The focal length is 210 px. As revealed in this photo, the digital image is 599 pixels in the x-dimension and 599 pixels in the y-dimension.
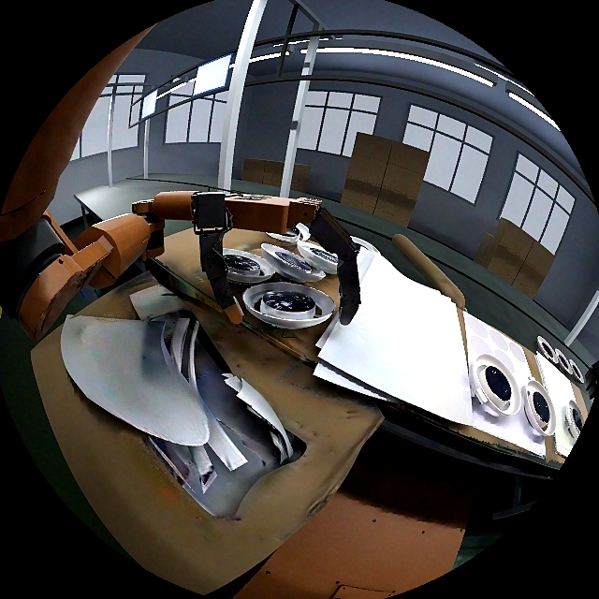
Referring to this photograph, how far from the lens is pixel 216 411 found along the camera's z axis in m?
0.30

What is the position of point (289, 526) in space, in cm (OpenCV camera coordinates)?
(-1.1, 24.7, 13.9)

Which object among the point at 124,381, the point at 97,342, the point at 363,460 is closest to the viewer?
the point at 124,381

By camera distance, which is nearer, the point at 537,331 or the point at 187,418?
the point at 187,418

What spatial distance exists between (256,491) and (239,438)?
9.3 centimetres

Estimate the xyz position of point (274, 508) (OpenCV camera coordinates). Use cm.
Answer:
(-2.8, 24.0, 16.1)

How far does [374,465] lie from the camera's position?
0.48m

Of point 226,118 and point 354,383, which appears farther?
point 226,118

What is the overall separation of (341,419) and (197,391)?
211 millimetres

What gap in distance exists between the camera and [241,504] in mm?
161

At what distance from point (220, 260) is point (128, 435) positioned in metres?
0.28

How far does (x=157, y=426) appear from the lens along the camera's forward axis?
0.630 feet

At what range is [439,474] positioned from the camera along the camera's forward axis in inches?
25.22

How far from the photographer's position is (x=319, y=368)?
28.1cm

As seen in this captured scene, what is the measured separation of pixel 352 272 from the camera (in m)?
0.26

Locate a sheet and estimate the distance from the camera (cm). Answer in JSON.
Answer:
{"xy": [389, 347], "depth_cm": 32.8}

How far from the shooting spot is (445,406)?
0.790 ft

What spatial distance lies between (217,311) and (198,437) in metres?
0.23
